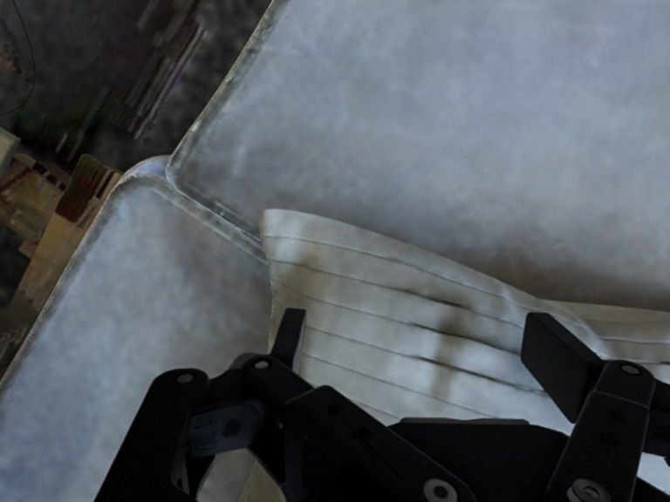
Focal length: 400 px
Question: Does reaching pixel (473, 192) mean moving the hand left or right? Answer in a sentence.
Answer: To bring the tool in line with pixel (473, 192), nudge it right.

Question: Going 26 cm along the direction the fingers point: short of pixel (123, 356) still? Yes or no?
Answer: no

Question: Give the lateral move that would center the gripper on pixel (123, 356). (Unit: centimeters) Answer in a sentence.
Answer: The lateral move that lines the hand up with pixel (123, 356) is 18.5 cm to the left.

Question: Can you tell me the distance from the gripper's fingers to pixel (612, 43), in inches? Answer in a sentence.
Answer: From the end effector fingertips to pixel (612, 43) it is 8.5 in.

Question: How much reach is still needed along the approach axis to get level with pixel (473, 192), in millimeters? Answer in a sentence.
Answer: In the gripper's forward direction, the gap from the tips to pixel (473, 192) measures 108 mm.

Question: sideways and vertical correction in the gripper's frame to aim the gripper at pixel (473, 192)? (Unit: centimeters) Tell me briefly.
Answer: You'd move 5.9 cm to the right and 3.7 cm up.

